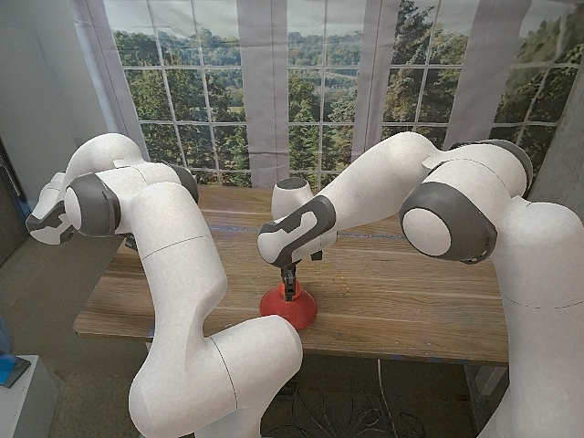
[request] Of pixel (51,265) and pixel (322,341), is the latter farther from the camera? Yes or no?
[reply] no
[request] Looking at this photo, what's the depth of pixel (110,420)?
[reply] 1729 millimetres
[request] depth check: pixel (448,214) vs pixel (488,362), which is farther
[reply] pixel (488,362)
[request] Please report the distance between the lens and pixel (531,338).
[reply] 515 millimetres
